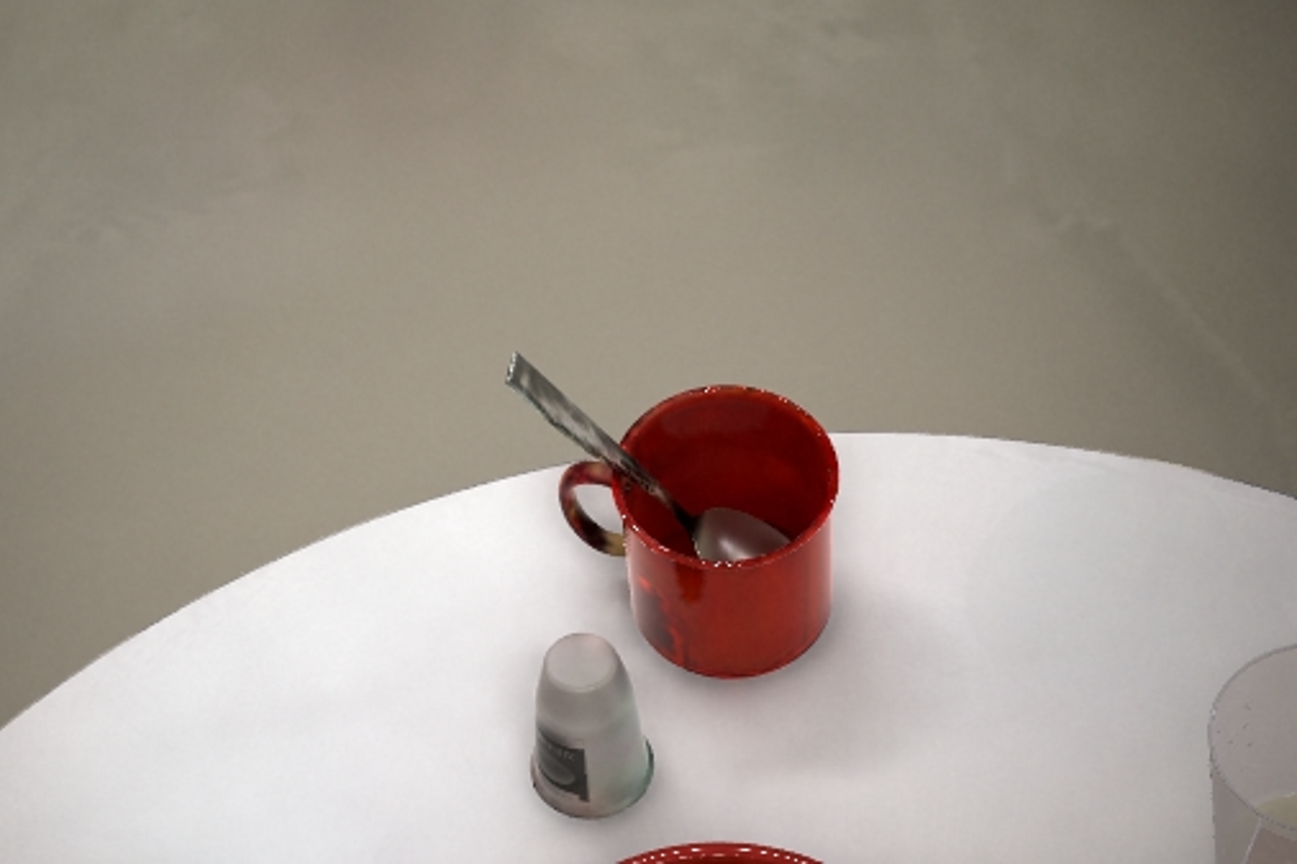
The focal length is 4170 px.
The camera sees the utensil @ (711, 529) at a depth of 1.61 m.
The shaker @ (611, 749) is roughly 0.04 m across.
From where the picture was taken, the shaker @ (611, 749) is about 1.55 m away.
